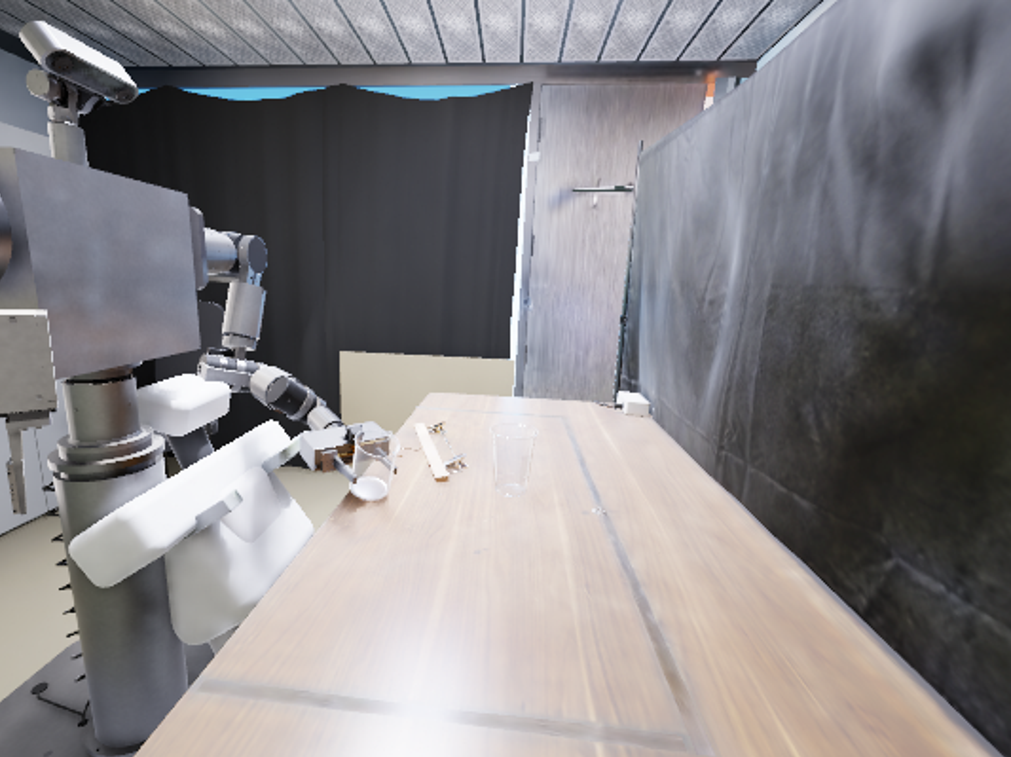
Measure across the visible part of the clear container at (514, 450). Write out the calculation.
Actual span ~ 14.2 cm
Edge pixels: (514, 423), (514, 496)
Span in the image = 496 - 423 = 73 px
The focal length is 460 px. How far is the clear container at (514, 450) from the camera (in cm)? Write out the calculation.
Depth = focal length * actual span / span in the image = 460 * 14.2 / 73 = 89.5 cm
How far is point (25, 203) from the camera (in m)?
0.590
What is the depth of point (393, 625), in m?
0.542
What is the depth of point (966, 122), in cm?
50.4
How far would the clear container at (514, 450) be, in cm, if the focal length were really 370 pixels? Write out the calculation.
Depth = focal length * actual span / span in the image = 370 * 14.2 / 73 = 72.0 cm
